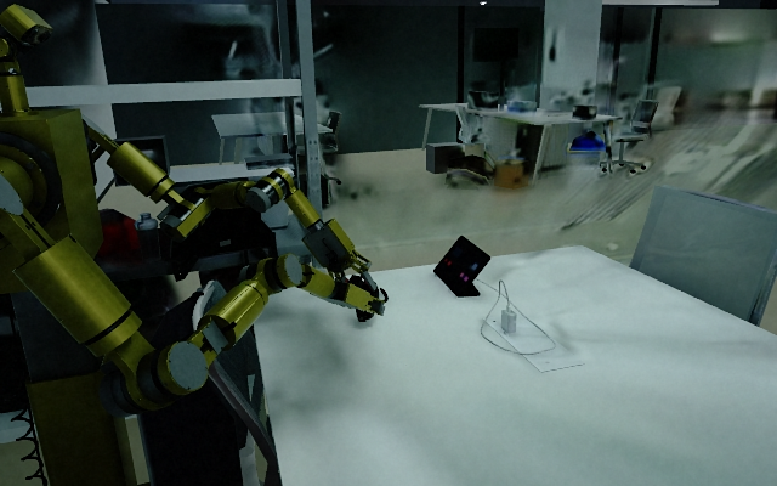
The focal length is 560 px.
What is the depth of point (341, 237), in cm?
139.0
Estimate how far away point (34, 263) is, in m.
0.706
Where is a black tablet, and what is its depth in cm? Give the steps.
Position in the image: (461, 264)
Edge pixels: (450, 290), (482, 250)
Span in the image = √((482 − 450)² + (290 − 250)²) = 51 px
Actual span ≈ 14.9 cm
Depth = focal length × actual span ÷ span in the image = 560 × 14.9 ÷ 51 = 163.6 cm
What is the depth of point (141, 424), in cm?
100.5
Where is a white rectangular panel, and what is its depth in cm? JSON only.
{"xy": [550, 361], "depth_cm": 125.9}
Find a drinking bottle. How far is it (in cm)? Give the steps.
Position in the image: (152, 243)
Edge pixels: (144, 212), (149, 262)
Span in the image = √((149 − 144)² + (262 − 212)²) = 50 px
Actual span ≈ 18.8 cm
Depth = focal length × actual span ÷ span in the image = 560 × 18.8 ÷ 50 = 210.6 cm
